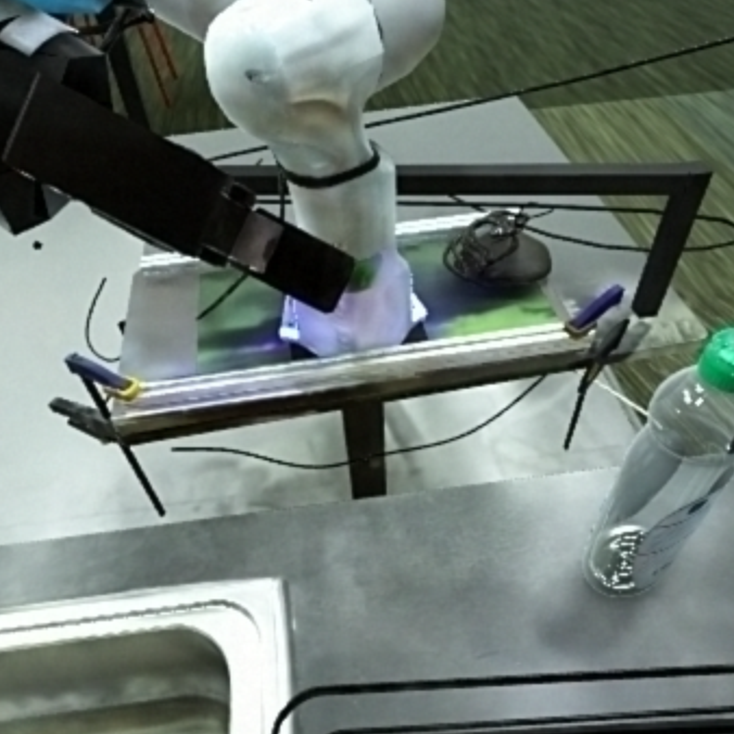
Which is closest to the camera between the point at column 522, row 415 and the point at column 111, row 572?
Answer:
point at column 111, row 572
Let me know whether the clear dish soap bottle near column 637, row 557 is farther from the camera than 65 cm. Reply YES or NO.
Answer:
NO
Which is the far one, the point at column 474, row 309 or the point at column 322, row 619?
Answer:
point at column 474, row 309
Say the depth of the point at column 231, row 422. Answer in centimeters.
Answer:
75.5
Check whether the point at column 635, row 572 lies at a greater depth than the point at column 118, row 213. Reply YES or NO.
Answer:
YES
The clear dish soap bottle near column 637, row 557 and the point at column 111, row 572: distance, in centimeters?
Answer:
38.9
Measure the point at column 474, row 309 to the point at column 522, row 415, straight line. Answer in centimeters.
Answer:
95.2
